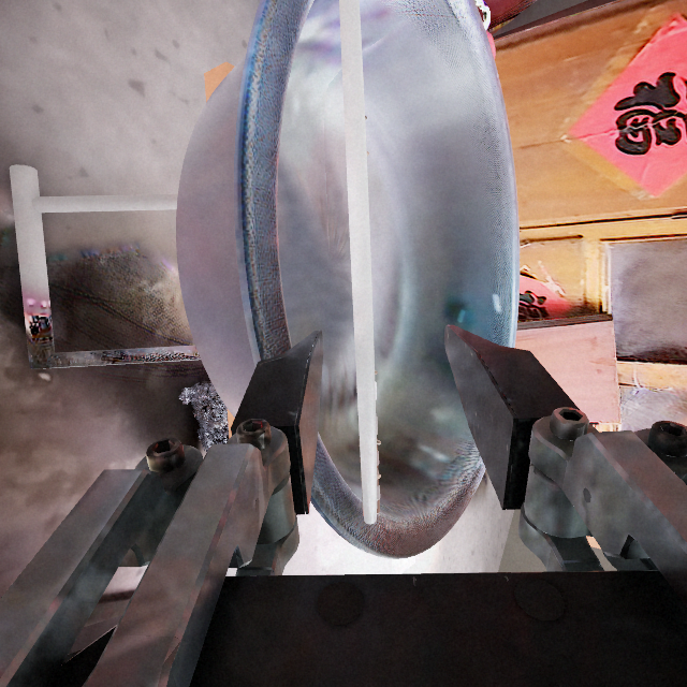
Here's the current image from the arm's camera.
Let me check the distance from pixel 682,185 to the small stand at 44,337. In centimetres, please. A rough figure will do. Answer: 89 cm
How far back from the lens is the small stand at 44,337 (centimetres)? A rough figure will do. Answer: 46 cm
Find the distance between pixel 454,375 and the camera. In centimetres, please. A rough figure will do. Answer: 12 cm
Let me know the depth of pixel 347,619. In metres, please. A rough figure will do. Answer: 0.04 m
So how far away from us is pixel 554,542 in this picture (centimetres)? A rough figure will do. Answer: 7 cm
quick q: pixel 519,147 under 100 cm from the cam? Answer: yes
